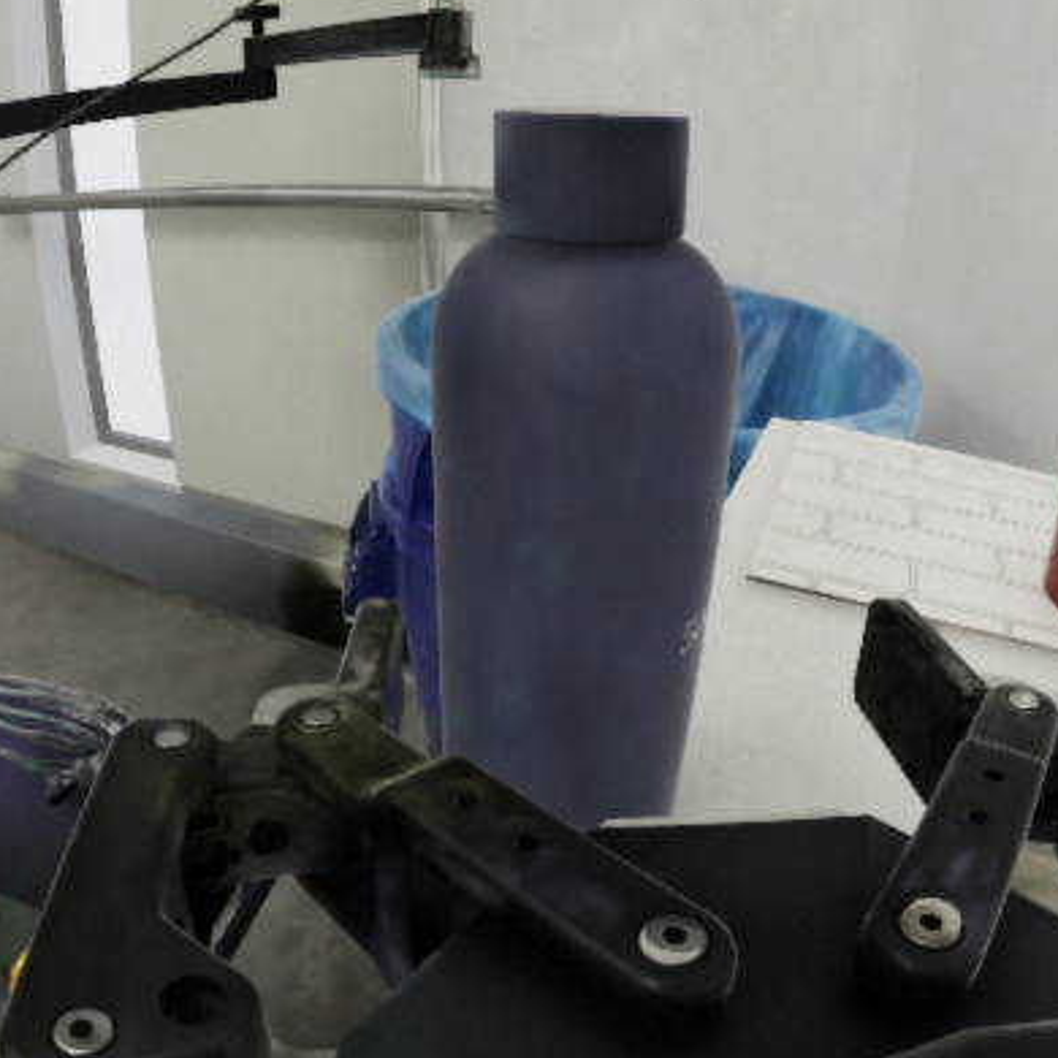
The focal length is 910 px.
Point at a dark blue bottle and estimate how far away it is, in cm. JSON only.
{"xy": [581, 709], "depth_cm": 21.4}
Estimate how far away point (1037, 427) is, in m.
0.865
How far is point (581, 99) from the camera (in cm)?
113.9
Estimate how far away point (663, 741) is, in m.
0.230
